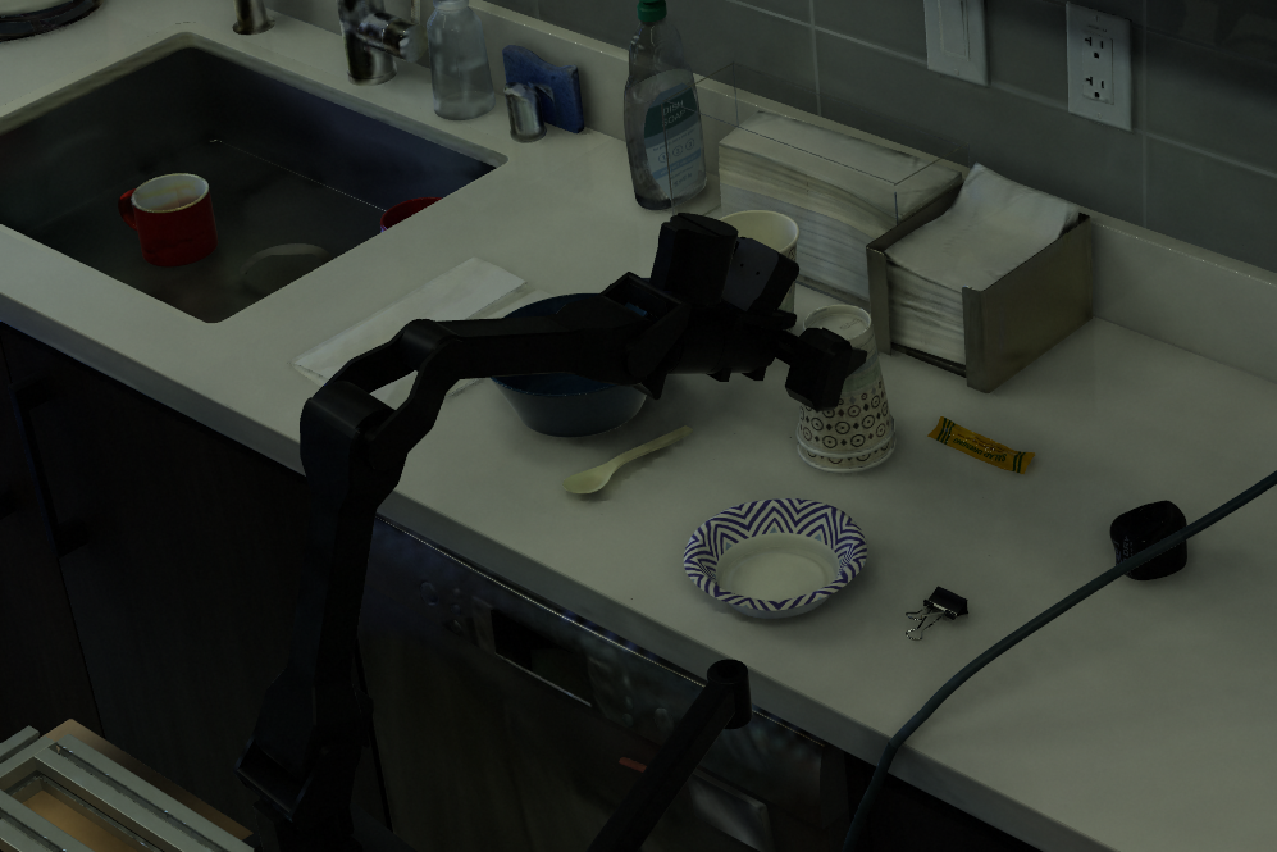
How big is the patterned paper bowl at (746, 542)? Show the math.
Real size ≈ 15.2 cm
Opposite edges: (683, 558), (865, 558)
Size in the image = 865 − 683 = 182 px
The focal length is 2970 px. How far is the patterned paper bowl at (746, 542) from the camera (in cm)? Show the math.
Distance = focal length × real size ÷ size in the image = 2970 × 15.2 ÷ 182 = 248.0 cm
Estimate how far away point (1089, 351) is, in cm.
276.2
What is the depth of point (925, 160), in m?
2.837
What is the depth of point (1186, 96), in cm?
263.2
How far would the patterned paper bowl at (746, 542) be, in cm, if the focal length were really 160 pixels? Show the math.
Distance = focal length × real size ÷ size in the image = 160 × 15.2 ÷ 182 = 13.4 cm
